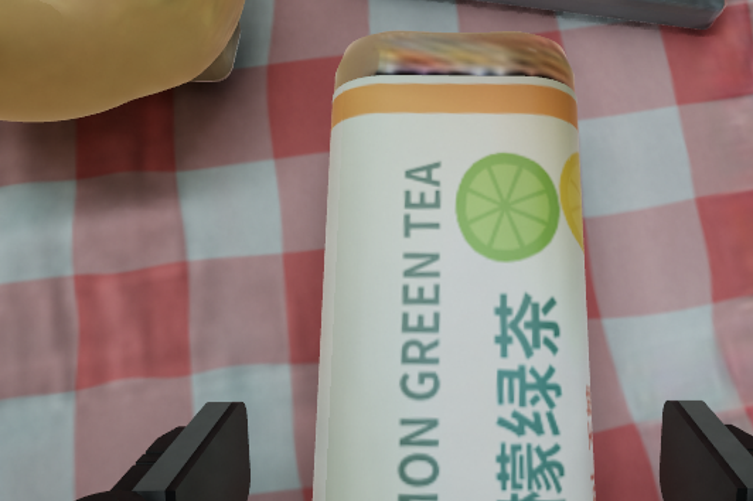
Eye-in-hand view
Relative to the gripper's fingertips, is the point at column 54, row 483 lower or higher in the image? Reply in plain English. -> In the image, the point at column 54, row 483 appears lower than the gripper's fingertips.
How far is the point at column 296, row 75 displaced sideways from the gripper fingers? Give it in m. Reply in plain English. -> The left-right offset of the point at column 296, row 75 with respect to the end effector is 0.049 m to the left.
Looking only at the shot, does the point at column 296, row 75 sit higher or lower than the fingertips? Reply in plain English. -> In the shot, the point at column 296, row 75 appears higher than the fingertips.
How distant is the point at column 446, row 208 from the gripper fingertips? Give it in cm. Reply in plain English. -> From the fingertips, the distance to the point at column 446, row 208 comes to 4.8 cm.
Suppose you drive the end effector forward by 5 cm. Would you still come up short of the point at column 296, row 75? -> yes
